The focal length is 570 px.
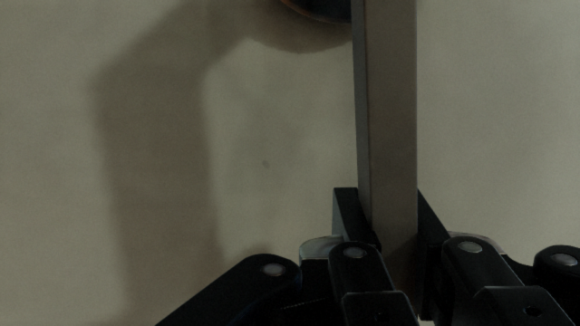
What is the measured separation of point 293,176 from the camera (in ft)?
0.674

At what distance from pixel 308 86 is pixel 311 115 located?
0.034ft

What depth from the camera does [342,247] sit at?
0.127 m

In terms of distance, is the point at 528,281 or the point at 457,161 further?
the point at 457,161

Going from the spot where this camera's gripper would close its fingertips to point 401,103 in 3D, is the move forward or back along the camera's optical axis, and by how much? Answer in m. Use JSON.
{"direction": "back", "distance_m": 0.042}

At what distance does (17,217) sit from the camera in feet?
0.674

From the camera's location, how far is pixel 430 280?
13.7 cm

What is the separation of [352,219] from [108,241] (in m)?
0.106

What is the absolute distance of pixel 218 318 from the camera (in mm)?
103

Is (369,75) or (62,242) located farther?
(62,242)

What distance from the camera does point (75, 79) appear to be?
7.48 inches

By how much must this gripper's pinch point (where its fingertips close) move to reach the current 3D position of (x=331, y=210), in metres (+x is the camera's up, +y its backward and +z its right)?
(-0.001, -0.039, -0.010)

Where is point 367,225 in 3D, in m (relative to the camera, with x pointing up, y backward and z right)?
(-0.016, -0.143, 0.019)

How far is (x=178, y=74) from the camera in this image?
0.627 ft

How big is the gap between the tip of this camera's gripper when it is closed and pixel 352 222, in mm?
29

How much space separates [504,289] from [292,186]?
0.364 feet

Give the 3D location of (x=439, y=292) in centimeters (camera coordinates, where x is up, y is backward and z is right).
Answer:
(-2.9, -13.0, 3.4)

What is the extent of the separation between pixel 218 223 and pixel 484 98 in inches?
4.11

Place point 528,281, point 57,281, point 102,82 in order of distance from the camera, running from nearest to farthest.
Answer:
point 528,281 < point 102,82 < point 57,281

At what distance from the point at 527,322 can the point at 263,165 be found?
122mm

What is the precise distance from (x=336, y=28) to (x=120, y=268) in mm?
118

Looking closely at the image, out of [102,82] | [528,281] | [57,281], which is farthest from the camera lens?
[57,281]

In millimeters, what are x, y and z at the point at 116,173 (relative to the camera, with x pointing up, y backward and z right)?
(-4, -202, -61)

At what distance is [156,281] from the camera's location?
0.712 ft

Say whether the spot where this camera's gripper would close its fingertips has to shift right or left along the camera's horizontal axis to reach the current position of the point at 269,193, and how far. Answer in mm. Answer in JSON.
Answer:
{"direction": "left", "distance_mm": 32}

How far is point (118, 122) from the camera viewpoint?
7.70 inches

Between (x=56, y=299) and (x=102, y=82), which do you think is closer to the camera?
(x=102, y=82)
